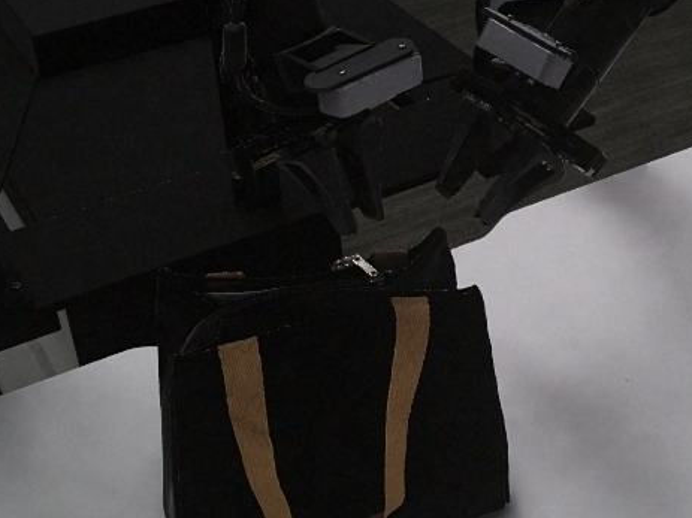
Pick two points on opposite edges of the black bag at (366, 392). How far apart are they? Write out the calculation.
Physical size ≈ 23.8 cm
Edge pixels: (161, 423), (495, 374)
Size in the image = √((495 - 161)² + (423 - 374)²) = 338 px
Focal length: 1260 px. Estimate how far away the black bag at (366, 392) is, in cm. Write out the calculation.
Distance = focal length × physical size / size in the image = 1260 × 23.8 / 338 = 88.7 cm
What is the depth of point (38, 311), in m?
1.180
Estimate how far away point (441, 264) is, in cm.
97.8
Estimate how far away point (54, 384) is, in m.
1.115
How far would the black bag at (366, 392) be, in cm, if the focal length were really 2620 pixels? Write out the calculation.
Distance = focal length × physical size / size in the image = 2620 × 23.8 / 338 = 184.5 cm
